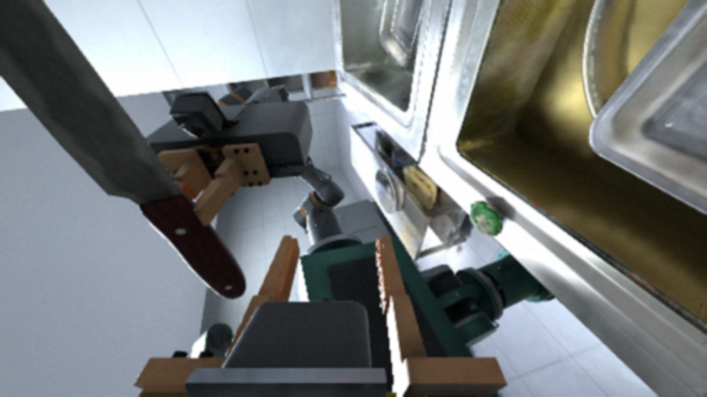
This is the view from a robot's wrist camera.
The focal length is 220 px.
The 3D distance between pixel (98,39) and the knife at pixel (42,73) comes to 53.6 in.
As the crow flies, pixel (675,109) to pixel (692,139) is 1.3 in.
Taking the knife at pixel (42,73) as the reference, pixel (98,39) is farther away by 31.7 in.
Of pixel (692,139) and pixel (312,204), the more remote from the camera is pixel (312,204).
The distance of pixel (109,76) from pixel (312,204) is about 45.1 in.
